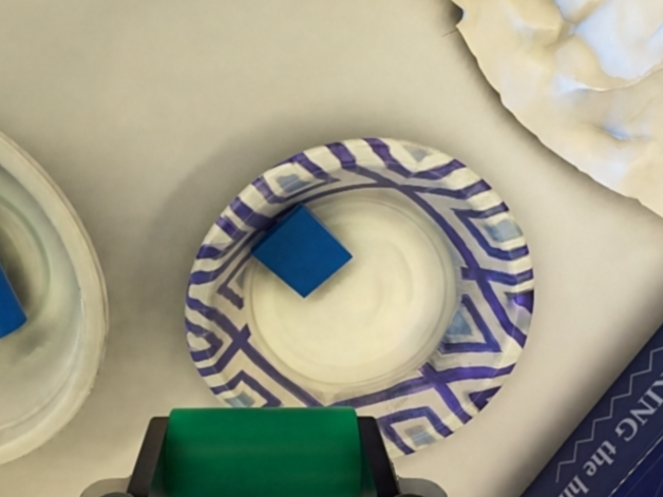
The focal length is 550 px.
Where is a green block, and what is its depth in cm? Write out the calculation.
Position in the image: (329, 444)
Edge pixels: (165, 454), (359, 453)
Apparent size = sqrt((359 - 165)^2 + (454 - 453)^2) = 194 px
Actual size: about 5.8 cm
Distance from the camera = focal length * actual size / apparent size = 550 * 5.8 / 194 = 16.4 cm
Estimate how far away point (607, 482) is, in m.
0.268
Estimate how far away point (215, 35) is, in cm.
22.5
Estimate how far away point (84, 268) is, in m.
0.199
